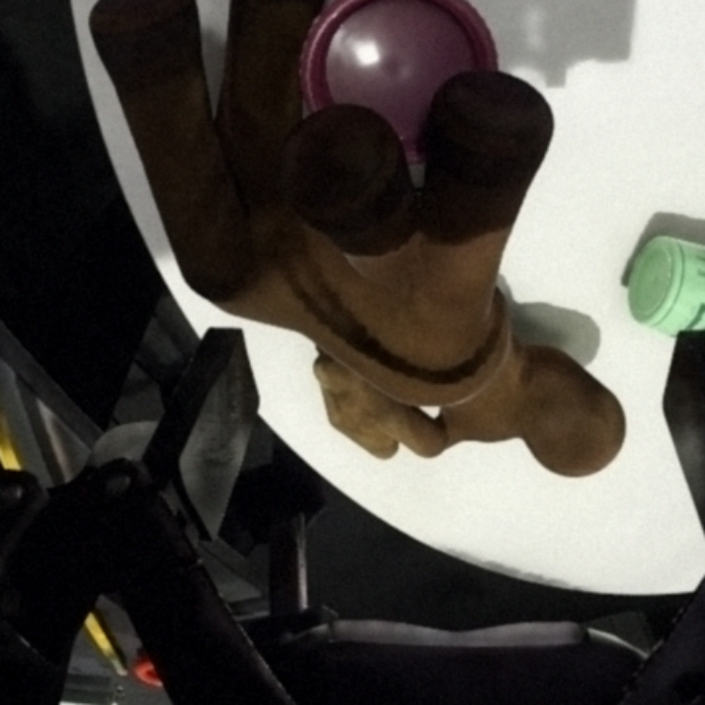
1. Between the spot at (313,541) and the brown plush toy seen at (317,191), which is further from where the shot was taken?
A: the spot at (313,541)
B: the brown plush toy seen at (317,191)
A
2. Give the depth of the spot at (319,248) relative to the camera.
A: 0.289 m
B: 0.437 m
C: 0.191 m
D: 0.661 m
C
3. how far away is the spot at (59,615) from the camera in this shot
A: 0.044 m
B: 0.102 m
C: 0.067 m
B
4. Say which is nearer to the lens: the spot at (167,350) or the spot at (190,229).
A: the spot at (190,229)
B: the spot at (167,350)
A
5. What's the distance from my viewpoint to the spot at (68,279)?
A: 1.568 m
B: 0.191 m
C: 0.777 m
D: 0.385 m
D
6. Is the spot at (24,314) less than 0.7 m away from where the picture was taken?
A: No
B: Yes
B
